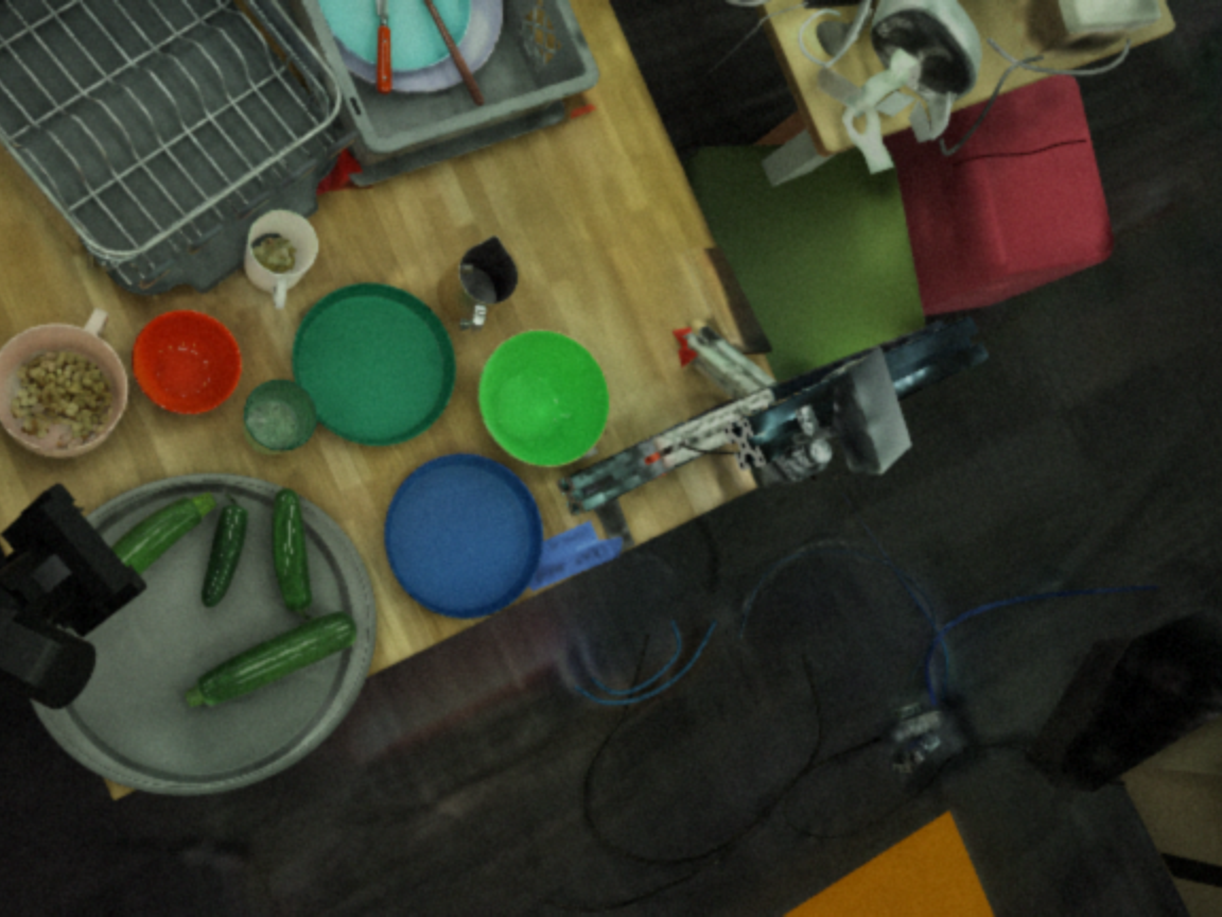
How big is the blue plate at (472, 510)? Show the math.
Physical size ~ 18.6 cm
Endpoints: (463, 454), (463, 619)
Size in pixels = 619 - 454 = 165 px
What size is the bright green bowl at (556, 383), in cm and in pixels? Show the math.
Physical size ~ 15.9 cm
Endpoints: (494, 348), (594, 447)
Size in pixels = sqrt((594 - 494)**2 + (447 - 348)**2) = 141 px
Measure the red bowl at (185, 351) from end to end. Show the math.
Physical size ~ 11.0 cm
Endpoints: (132, 361), (241, 361)
Size in pixels = 241 - 132 = 109 px
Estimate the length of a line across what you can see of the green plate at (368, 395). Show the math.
Physical size ~ 18.8 cm
Endpoints: (333, 290), (417, 436)
Size in pixels = sqrt((417 - 333)**2 + (436 - 290)**2) = 168 px
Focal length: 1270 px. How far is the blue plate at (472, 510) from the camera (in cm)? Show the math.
Depth = focal length * physical size / size in pixels = 1270 * 18.6 / 165 = 143.2 cm
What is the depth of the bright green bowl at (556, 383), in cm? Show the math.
Depth = focal length * physical size / size in pixels = 1270 * 15.9 / 141 = 143.2 cm
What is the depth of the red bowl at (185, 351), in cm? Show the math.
Depth = focal length * physical size / size in pixels = 1270 * 11.0 / 109 = 128.2 cm
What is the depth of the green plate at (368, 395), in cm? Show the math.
Depth = focal length * physical size / size in pixels = 1270 * 18.8 / 168 = 142.1 cm
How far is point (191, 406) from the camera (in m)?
1.34
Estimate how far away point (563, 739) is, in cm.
220.2
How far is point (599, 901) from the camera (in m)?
2.18
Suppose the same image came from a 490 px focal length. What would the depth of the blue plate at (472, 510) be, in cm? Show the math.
Depth = focal length * physical size / size in pixels = 490 * 18.6 / 165 = 55.2 cm
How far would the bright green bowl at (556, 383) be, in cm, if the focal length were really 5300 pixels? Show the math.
Depth = focal length * physical size / size in pixels = 5300 * 15.9 / 141 = 597.7 cm
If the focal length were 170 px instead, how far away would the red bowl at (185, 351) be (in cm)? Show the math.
Depth = focal length * physical size / size in pixels = 170 * 11.0 / 109 = 17.2 cm
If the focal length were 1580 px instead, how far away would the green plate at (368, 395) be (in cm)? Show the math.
Depth = focal length * physical size / size in pixels = 1580 * 18.8 / 168 = 176.8 cm
